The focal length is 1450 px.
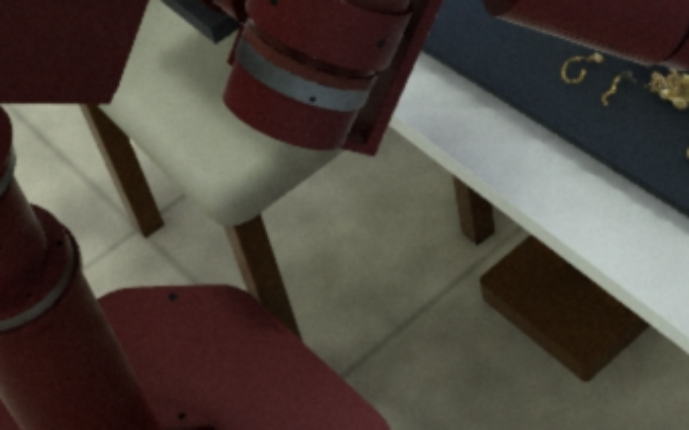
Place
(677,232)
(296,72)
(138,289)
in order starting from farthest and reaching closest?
(138,289) → (677,232) → (296,72)

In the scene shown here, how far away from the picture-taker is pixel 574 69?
136.6 centimetres

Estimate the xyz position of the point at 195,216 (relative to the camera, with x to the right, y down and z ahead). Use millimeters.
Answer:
(-237, 1, 2339)

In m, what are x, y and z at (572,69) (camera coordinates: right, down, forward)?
(0.217, -0.138, 1.366)

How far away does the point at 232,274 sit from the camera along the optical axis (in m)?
2.254

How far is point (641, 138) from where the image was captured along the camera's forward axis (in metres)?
1.301

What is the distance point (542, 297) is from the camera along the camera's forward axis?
208.1 cm

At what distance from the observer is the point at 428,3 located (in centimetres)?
89.7

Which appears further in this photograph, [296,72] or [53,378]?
[53,378]

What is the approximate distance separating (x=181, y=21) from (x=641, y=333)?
0.785 meters

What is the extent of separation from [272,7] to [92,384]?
0.720 metres

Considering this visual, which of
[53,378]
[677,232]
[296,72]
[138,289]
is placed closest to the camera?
[296,72]

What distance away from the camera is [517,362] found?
2.074 meters

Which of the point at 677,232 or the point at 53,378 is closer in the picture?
the point at 677,232

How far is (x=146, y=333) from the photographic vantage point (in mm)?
1921

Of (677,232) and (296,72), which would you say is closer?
(296,72)

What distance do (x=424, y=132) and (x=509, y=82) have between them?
95 millimetres

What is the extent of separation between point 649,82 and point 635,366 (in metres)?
0.785

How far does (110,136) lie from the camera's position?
214.9 cm

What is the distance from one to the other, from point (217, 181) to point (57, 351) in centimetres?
39.4

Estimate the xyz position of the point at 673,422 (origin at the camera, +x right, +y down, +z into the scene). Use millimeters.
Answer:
(453, 287, 1972)

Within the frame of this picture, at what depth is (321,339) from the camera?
2153mm

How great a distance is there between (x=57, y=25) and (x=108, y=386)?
20.81 inches
